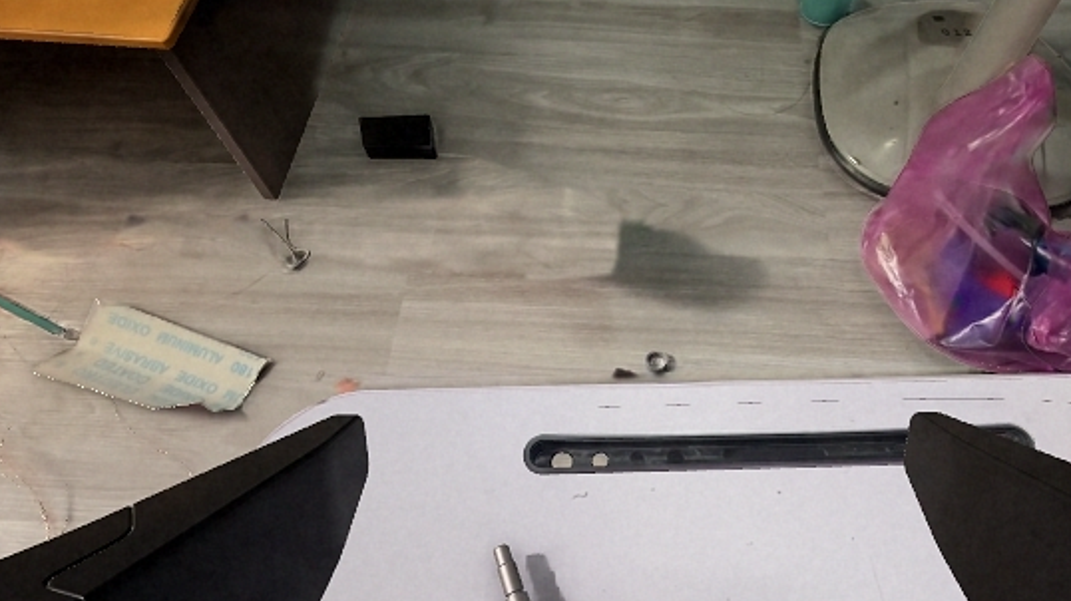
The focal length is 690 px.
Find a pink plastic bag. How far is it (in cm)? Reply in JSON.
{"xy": [984, 192], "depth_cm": 59.9}
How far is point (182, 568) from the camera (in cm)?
6.6
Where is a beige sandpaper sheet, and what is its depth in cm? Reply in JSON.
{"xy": [168, 373], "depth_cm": 65.5}
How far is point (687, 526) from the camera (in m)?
0.362
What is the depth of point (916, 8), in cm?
91.3
